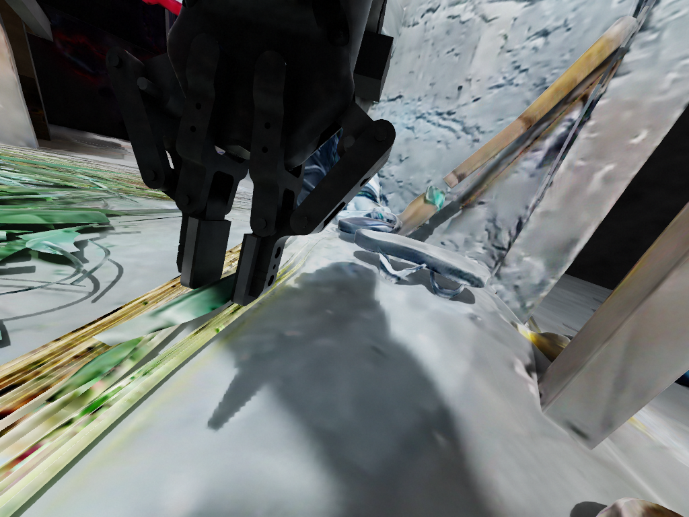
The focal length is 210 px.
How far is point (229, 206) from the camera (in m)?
0.116
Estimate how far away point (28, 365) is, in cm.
11.7
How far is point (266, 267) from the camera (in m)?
0.102
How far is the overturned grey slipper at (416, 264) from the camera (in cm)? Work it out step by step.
Actual span ≈ 20.7 cm
Edges: (362, 248), (485, 286)
Span in the image = √((485 - 362)² + (286 - 248)²) = 129 px
Distance = focal length × actual span / span in the image = 210 × 20.7 / 129 = 33.7 cm
